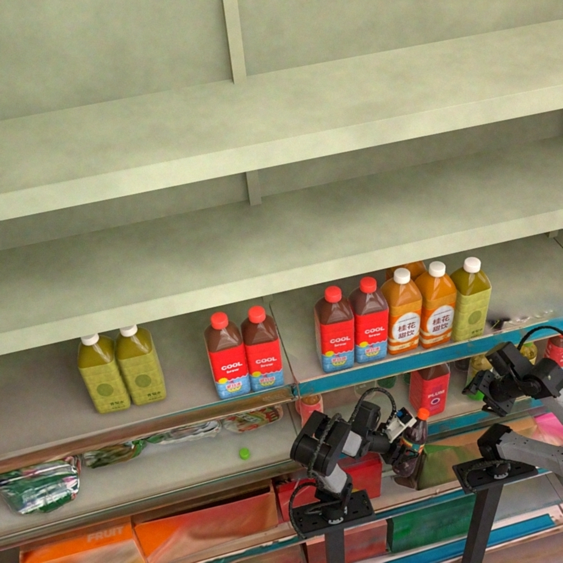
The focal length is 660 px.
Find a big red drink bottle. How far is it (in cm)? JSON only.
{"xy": [262, 345], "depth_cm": 154.8}
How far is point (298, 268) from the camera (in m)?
1.482
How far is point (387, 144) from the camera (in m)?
1.696
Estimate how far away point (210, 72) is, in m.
1.460
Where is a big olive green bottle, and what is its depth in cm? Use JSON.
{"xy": [468, 319], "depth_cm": 166.7}
